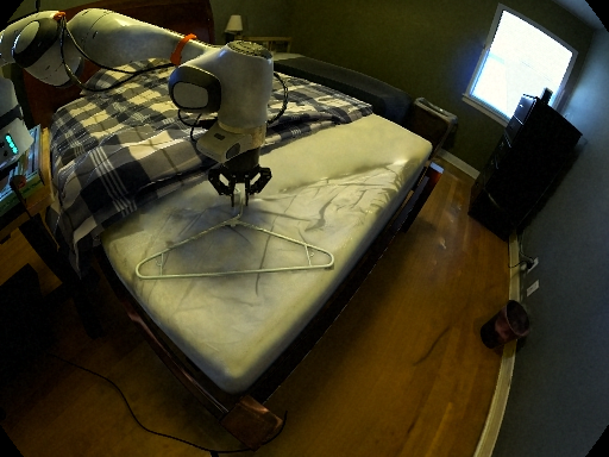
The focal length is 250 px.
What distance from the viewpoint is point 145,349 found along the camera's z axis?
808 mm

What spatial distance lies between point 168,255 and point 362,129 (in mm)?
950

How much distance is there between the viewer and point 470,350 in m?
1.032

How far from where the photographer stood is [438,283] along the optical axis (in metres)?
1.318

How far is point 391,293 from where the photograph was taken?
1227mm

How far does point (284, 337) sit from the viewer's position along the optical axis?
426mm

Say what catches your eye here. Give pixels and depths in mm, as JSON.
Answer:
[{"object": "waste bin", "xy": [508, 329], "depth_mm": 900}, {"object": "white hanger", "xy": [234, 223], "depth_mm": 530}]

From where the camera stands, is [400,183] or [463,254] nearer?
[400,183]

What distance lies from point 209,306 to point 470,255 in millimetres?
1790

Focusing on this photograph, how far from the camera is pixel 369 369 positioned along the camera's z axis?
0.934 meters

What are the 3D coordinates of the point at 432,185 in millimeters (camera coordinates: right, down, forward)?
(727, -247, 1276)

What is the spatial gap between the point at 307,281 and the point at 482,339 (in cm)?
129.0

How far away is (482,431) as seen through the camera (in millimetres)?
710

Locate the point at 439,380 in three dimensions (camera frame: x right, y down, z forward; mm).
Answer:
(643, 723, 914)

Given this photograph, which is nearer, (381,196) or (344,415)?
(381,196)

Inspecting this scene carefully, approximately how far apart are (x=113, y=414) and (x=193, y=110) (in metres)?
1.108

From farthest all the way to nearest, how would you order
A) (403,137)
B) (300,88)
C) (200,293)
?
(300,88), (403,137), (200,293)

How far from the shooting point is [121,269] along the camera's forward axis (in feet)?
1.363
